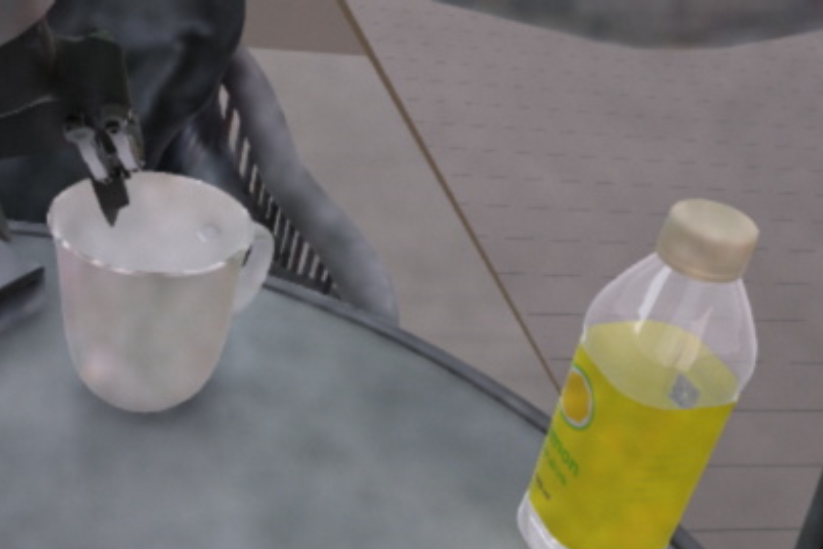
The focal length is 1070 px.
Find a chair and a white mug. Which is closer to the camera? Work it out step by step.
Chair: pixel (297, 201), depth ≈ 77.1 cm
White mug: pixel (154, 339), depth ≈ 49.0 cm
Depths: 49.0 < 77.1
Answer: white mug
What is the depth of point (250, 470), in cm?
51.7
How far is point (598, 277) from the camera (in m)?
2.26
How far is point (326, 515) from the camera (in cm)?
49.9
